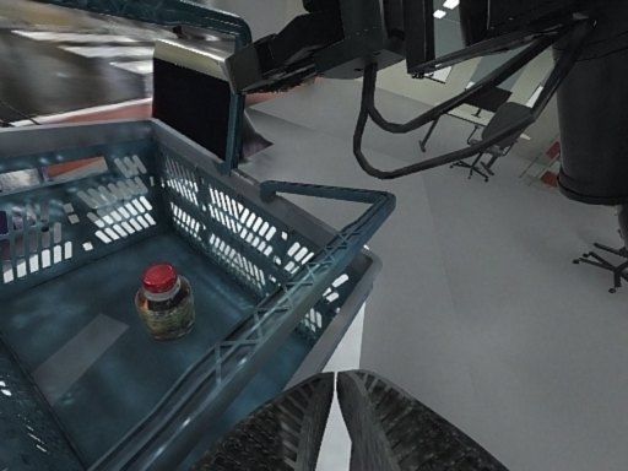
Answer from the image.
I need to move sideways to line up with the dark teal crate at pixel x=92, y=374, and the move is 30 cm left.
Per the wrist feed, pointing the jaws at pixel x=572, y=72 needs a move up.
Measured along the approach axis, the fingertips are short of the dark teal crate by 20 cm.
